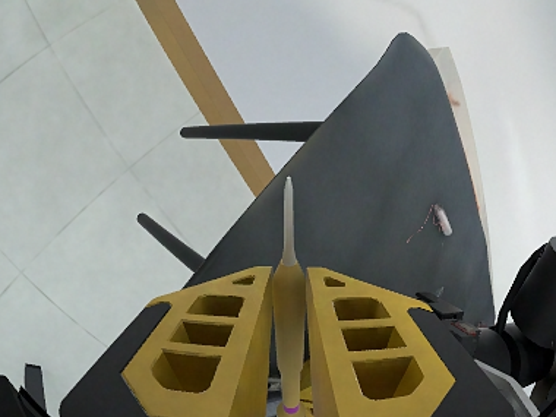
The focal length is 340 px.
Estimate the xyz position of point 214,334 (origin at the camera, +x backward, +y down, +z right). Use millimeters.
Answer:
(-66, 26, -13)

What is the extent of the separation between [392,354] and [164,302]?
0.162ft

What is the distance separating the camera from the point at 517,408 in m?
0.102

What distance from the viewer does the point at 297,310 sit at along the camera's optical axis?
9.4cm

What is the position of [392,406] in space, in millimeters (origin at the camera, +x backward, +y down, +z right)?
(-40, 28, 15)

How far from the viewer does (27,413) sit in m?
0.011

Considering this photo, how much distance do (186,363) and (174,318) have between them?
1.2cm

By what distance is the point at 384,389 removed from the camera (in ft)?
0.190

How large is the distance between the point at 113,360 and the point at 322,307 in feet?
0.143

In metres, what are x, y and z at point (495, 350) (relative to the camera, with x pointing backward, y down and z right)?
(-0.174, 0.096, 0.138)

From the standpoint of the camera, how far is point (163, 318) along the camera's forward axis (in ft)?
0.214

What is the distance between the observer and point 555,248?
0.161 m

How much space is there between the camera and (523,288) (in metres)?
0.184

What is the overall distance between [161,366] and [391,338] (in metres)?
0.045

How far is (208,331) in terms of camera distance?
2.59 inches

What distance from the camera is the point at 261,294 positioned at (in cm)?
7.7

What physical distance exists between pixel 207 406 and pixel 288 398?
100 mm

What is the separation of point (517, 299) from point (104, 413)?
0.801 ft
